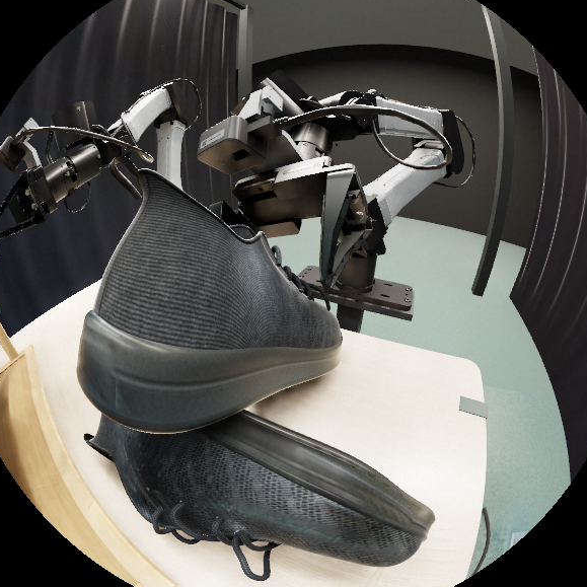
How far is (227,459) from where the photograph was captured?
3.66 inches

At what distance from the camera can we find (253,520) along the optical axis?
0.07m

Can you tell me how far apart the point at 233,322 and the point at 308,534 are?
11.0 cm

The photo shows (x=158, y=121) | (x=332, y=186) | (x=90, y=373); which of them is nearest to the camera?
(x=90, y=373)

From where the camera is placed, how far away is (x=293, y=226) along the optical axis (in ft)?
0.73

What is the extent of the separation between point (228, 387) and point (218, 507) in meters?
0.07

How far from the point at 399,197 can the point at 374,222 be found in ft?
0.27

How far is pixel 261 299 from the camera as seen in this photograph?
0.13m

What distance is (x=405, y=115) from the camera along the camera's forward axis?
107 millimetres

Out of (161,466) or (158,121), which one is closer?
(161,466)

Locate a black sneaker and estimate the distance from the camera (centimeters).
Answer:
[162,308], 8.0 centimeters

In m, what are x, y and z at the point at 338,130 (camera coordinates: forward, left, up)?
(0.219, -0.051, 0.186)

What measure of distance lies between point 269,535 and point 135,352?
0.365ft

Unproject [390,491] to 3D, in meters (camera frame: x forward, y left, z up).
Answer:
(0.074, -0.045, -0.092)

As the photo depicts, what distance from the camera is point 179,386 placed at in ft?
0.26

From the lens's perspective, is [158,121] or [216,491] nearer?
[216,491]

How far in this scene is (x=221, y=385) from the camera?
0.10 metres

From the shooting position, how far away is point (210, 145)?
133 millimetres
